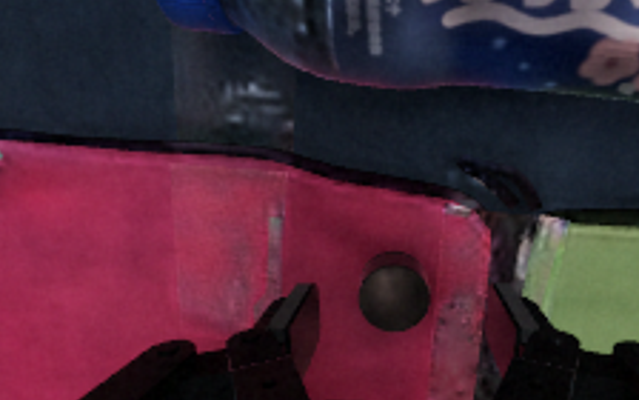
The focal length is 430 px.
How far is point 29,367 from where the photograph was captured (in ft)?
0.809

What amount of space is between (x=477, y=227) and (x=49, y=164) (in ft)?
0.643

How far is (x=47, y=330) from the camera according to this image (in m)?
0.241

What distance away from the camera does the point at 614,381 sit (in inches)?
3.30

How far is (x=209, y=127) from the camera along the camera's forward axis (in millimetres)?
210

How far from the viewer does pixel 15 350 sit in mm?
246

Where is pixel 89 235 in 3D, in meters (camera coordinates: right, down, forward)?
(-0.101, 0.020, 0.227)

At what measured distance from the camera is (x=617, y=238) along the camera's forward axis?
17.9cm

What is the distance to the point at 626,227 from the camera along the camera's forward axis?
17.7cm

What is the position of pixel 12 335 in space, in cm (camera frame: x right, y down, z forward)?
(-14.7, 7.2, 24.5)

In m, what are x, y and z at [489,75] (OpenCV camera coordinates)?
(0.059, -0.040, 0.140)

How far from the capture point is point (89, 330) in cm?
23.7

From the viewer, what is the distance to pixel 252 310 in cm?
21.9

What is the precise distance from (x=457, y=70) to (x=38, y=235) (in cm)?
20.5
